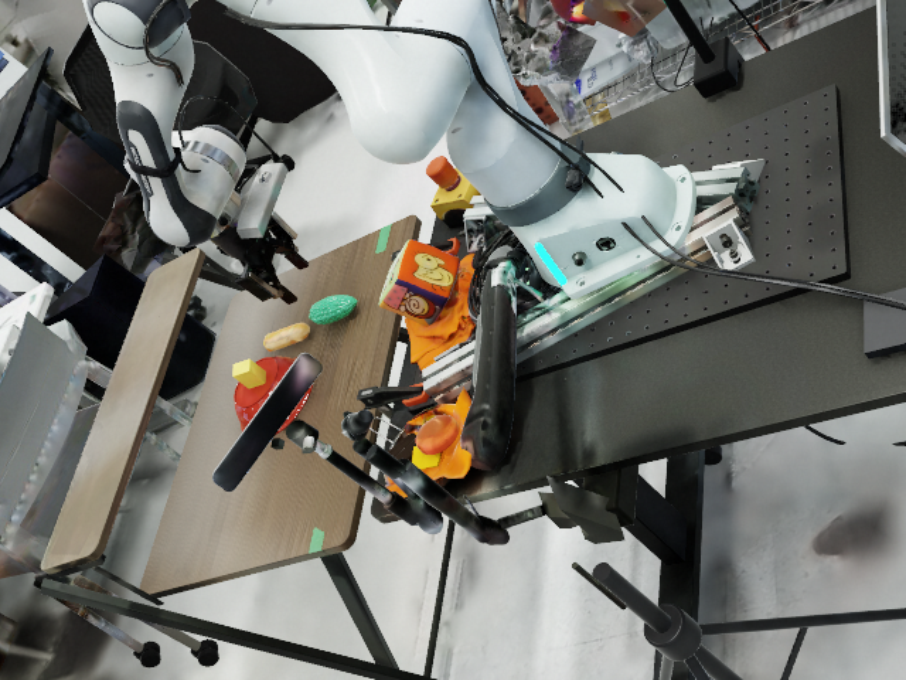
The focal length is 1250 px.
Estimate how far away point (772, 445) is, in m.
2.177
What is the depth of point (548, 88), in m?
2.888
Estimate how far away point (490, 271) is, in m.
1.585
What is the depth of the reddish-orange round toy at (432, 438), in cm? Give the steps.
Actual span ≈ 5.9 cm
Edge pixels: (420, 451), (453, 418)
Span in the image = √((453 - 420)² + (451 - 418)²) = 47 px
Distance = focal length · actual span / span in the image = 1250 · 5.9 / 47 = 156.9 cm
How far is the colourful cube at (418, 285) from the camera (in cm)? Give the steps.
Actual span ≈ 10.4 cm
Edge pixels: (405, 317), (434, 248)
Span in the image = √((434 - 405)² + (317 - 248)²) = 75 px
Distance = focal length · actual span / span in the image = 1250 · 10.4 / 75 = 173.3 cm
